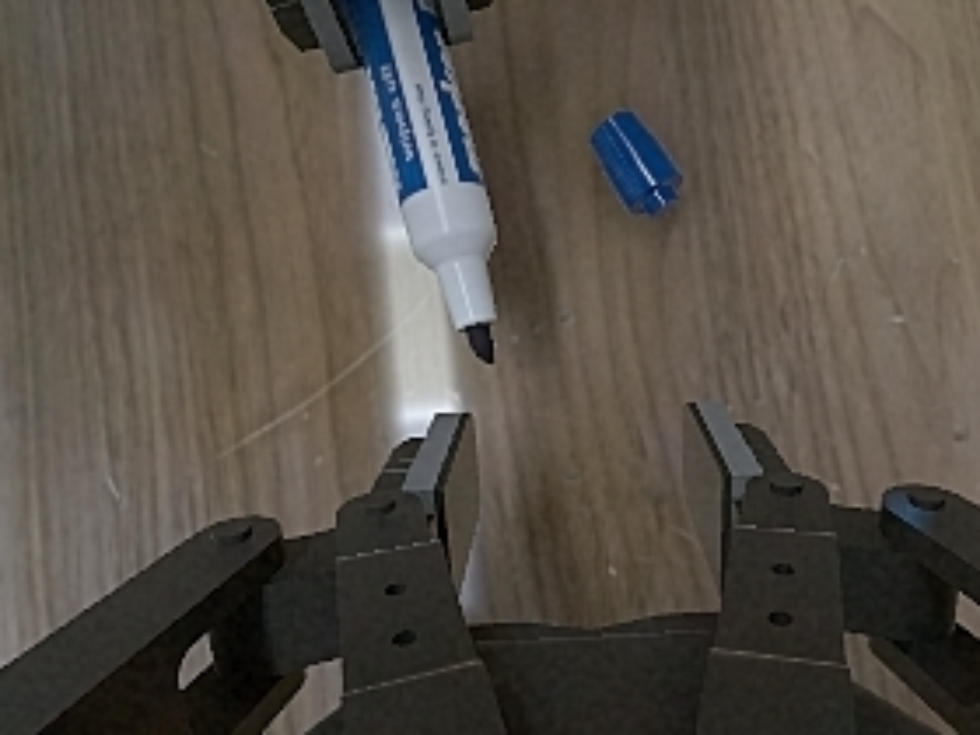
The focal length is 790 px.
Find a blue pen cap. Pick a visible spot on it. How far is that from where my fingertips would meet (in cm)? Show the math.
Where the fingertips would meet: pixel (580, 463), depth ~ 15.6 cm
Blue pen cap: pixel (628, 162), depth ~ 21.5 cm
Forward = object depth - fingertip depth = 21.5 - 15.6 = 5.9 cm
Right of the fingertips ~ 1.1 cm
Down from the fingertips ~ -7.5 cm
Total distance = sqrt(forward**2 + right**2 + down**2) = sqrt(5.9**2 + 1.1**2 + (-7.5)**2) = 9.6 cm
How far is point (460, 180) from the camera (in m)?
0.16
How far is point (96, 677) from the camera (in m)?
0.08
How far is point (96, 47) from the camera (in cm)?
23.0
